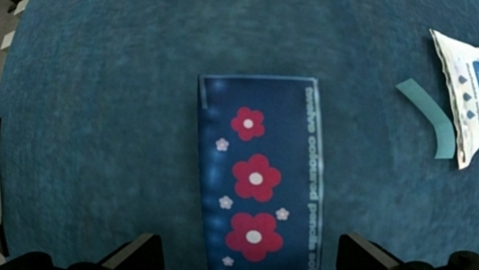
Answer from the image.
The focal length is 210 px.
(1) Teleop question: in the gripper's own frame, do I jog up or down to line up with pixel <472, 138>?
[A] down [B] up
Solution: [B]
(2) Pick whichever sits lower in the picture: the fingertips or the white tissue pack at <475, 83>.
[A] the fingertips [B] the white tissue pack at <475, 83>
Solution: [A]
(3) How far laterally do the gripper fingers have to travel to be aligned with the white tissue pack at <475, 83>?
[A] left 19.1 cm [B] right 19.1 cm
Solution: [B]
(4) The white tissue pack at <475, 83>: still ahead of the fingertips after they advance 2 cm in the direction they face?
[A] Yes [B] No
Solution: [B]
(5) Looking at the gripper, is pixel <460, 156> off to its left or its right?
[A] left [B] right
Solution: [B]
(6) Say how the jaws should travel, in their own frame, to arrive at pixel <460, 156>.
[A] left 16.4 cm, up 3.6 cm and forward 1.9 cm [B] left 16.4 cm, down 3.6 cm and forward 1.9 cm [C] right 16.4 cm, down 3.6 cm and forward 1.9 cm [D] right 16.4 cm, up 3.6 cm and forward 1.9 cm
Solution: [D]
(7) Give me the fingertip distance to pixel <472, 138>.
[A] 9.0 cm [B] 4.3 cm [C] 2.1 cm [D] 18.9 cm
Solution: [D]
